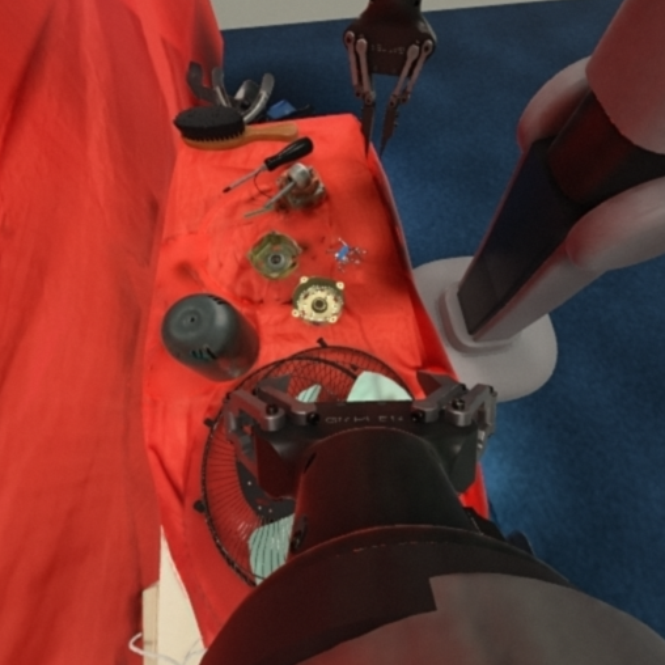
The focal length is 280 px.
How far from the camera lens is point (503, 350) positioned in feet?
3.075

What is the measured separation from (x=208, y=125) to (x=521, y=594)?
724 mm

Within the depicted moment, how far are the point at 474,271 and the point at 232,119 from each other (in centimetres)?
67.1

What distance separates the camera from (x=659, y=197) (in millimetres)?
299

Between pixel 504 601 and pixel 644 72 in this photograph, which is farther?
pixel 644 72

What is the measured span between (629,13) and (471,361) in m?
0.805

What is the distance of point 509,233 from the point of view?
1.785 ft

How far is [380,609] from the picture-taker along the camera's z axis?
0.101 ft

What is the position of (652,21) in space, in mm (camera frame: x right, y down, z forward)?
(293, -284, 248)

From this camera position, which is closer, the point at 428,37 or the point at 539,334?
the point at 428,37

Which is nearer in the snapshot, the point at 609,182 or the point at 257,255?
the point at 609,182

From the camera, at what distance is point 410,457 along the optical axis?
0.077 metres

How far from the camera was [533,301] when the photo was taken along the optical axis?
586 mm

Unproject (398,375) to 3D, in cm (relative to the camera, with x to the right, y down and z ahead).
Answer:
(10.0, 6.3, 42.4)

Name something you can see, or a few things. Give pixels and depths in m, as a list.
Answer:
- wooden brush (229, 122): 0.553 m
- gold motor housing (261, 253): 0.511 m
- dark motor cover (212, 347): 0.351 m
- black handled screwdriver (288, 155): 0.552 m
- copper wound stator (309, 193): 0.503 m
- black fan grille (248, 477): 0.334 m

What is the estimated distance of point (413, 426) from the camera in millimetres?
115

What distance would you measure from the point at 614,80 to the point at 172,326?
0.561m

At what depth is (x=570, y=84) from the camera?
1.225ft
